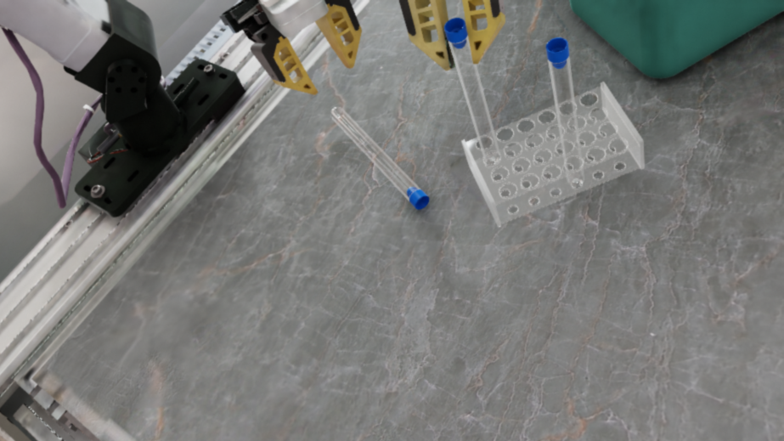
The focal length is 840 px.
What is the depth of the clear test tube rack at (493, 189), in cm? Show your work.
Physical span ≈ 13.4 cm
Opposite edges: (478, 185), (630, 122)
Apparent span = sqrt((630 - 478)^2 + (185 - 122)^2) = 165 px
Depth = focal length * physical span / apparent span = 840 * 13.4 / 165 = 68.2 cm
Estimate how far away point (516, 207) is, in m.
0.719
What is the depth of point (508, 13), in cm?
84.9
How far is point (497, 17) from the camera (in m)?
0.585
